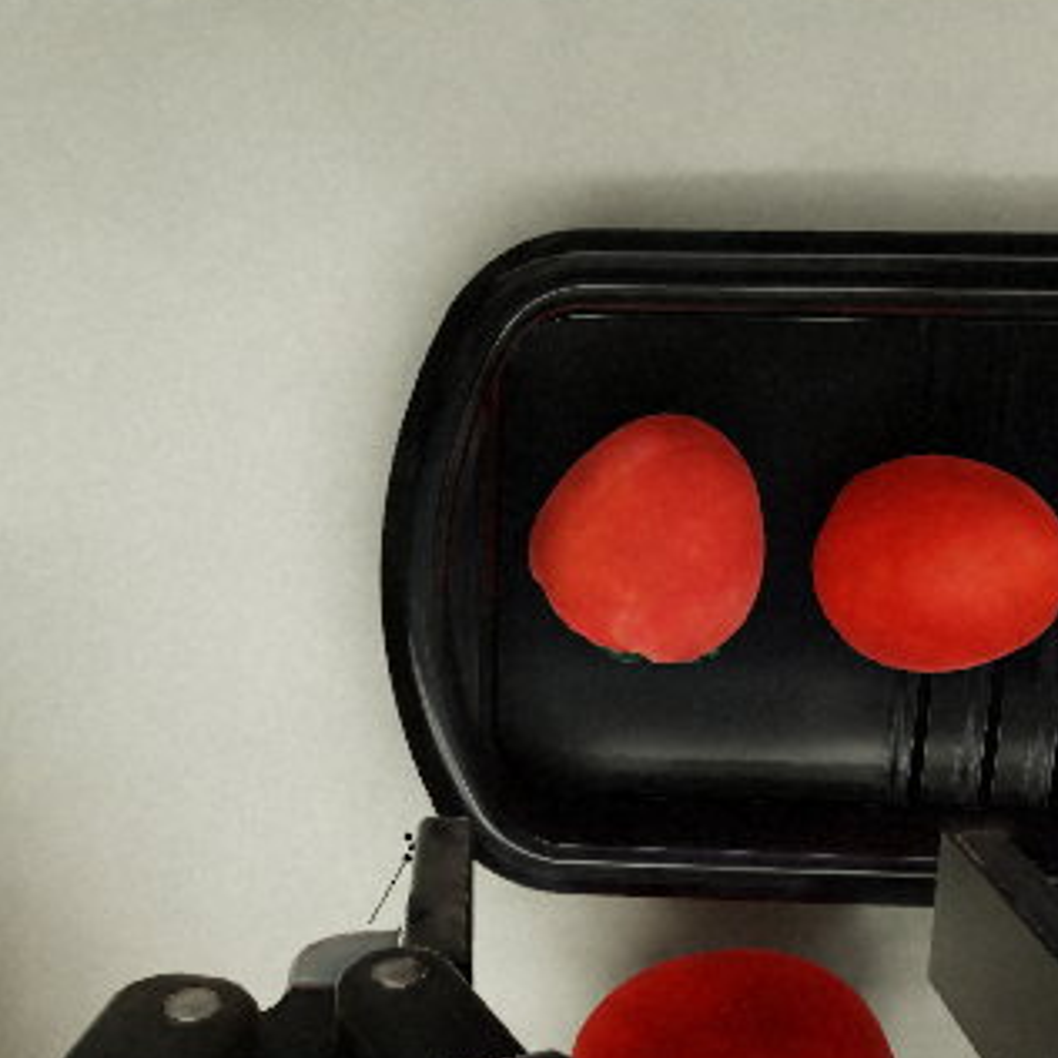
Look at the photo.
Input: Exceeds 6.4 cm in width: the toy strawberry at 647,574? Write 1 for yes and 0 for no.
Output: 0
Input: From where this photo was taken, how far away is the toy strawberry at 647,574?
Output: The camera is 0.267 m from the toy strawberry at 647,574.
